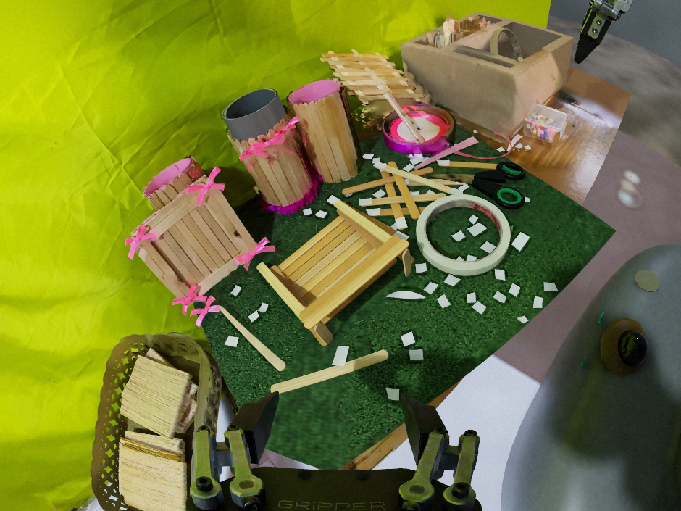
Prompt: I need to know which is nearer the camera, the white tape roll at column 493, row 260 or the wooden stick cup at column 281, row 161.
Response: The white tape roll is closer to the camera.

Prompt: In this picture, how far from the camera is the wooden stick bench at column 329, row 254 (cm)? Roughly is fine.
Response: Somewhere near 33 cm.

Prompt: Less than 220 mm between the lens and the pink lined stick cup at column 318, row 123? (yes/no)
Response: no

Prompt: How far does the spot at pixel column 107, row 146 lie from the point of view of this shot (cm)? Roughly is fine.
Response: The camera is 27 cm from the spot at pixel column 107, row 146.

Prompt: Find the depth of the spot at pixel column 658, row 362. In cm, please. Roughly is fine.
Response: Somewhere near 22 cm.

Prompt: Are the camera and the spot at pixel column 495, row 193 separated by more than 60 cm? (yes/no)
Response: no

